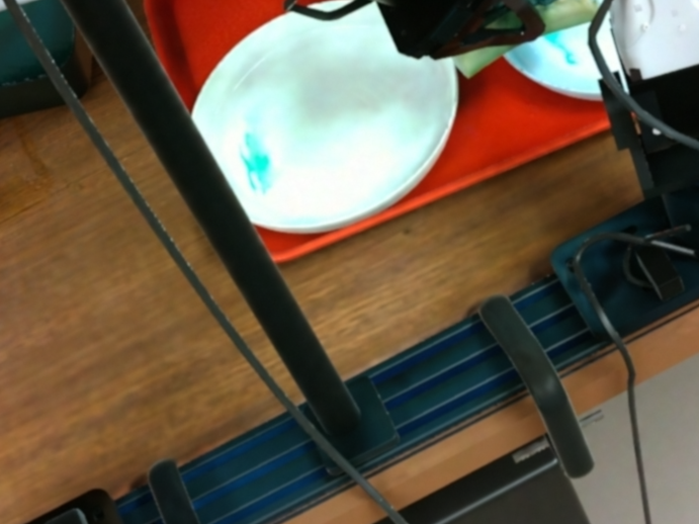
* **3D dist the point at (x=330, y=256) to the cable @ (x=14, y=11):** 0.49m.
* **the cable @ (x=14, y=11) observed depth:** 0.81m.
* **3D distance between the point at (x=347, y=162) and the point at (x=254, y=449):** 0.21m.
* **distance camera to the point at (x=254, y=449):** 1.20m.
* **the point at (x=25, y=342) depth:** 1.31m.
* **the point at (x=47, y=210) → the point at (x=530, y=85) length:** 0.34m.
